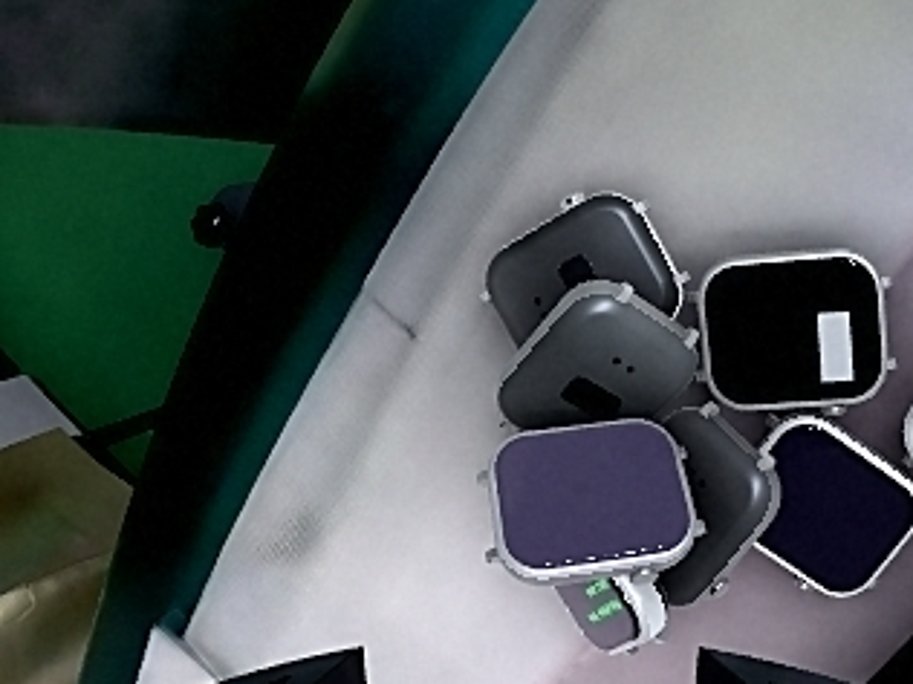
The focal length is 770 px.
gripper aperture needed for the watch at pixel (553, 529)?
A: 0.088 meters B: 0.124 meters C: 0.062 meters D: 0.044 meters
D
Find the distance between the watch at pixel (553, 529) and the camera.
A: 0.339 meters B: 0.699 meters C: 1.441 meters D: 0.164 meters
D
